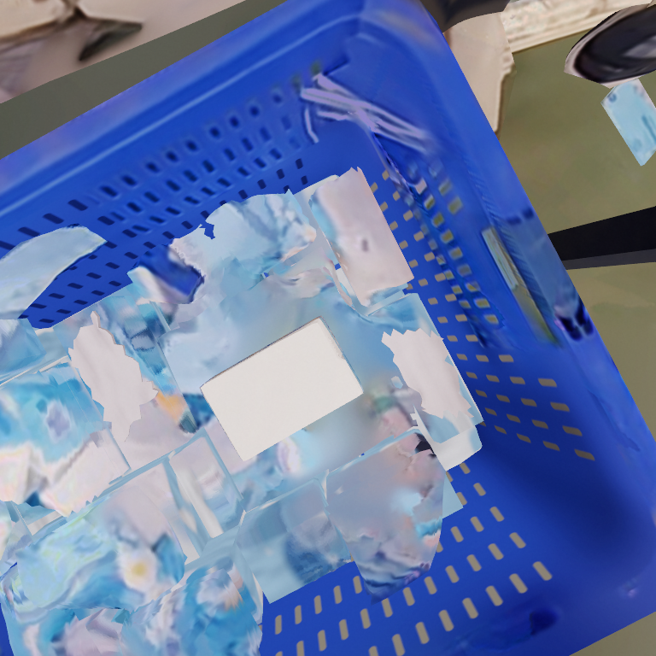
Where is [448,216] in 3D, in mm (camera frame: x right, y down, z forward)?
(103, -96, 541)

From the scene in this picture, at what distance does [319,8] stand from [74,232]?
275 mm

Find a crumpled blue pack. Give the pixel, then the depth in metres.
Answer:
[65,571], 0.589 metres

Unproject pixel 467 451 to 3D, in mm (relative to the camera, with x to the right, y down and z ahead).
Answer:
(166, 147, 747)

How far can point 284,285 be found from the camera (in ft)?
2.29

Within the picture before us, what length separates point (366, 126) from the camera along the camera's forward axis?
1.989 ft

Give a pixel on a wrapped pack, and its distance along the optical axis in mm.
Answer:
(160, 281), 654 mm

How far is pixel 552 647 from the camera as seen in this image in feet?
1.52

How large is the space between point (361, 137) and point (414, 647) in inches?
18.62

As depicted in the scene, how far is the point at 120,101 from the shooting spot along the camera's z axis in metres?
0.44

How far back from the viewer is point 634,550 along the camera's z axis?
1.624ft

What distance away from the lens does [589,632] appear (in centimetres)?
46.2

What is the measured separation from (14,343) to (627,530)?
562mm

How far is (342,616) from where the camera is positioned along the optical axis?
0.61 m

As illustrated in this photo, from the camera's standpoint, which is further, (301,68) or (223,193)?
(223,193)

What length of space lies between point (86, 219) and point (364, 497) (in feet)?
1.19

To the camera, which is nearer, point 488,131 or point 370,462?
point 488,131

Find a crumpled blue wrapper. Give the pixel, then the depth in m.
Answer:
(395, 530), 0.606 m

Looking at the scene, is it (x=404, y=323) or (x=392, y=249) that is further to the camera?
(x=404, y=323)

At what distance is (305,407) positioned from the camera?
0.64 metres
